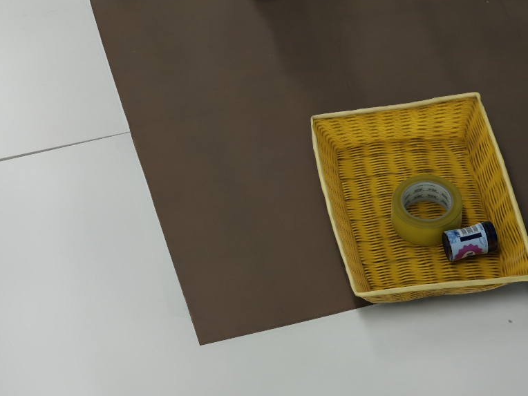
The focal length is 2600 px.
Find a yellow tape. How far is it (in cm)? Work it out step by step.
Location: (429, 233)
Endpoints: (426, 174), (426, 246)
Apparent span = 246 − 174 = 72 px
True span ≈ 12.0 cm
Distance from the camera = focal length × true span ÷ apparent span = 2600 × 12.0 ÷ 72 = 433.3 cm
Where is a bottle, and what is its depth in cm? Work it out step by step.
Location: (476, 235)
Endpoints: (443, 247), (486, 237)
Apparent span = √((486 − 443)² + (247 − 237)²) = 44 px
True span ≈ 7.2 cm
Distance from the camera = focal length × true span ÷ apparent span = 2600 × 7.2 ÷ 44 = 425.5 cm
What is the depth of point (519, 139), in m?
4.277
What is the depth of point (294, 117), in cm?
434.1
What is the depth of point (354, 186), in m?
4.214
